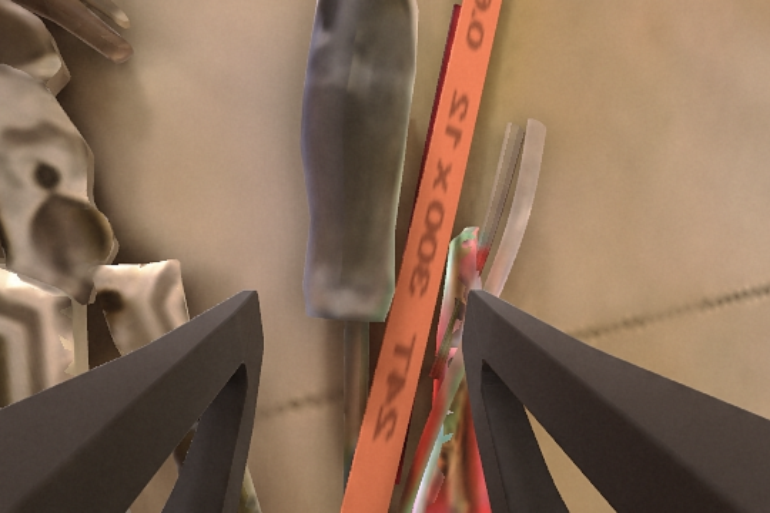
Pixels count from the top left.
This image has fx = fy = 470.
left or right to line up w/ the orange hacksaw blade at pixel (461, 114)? right
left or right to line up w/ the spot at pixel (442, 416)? right
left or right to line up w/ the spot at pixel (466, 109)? right
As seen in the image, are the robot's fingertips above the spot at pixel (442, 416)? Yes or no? yes
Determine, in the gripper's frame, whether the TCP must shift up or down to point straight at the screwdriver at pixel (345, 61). up
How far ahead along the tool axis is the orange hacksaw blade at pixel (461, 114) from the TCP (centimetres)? 9.0 centimetres
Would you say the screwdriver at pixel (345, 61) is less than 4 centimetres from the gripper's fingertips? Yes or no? no
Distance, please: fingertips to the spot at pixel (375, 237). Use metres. 0.043 metres
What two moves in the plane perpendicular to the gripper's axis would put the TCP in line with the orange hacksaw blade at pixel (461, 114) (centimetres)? right 3.5 centimetres; up 1.8 centimetres
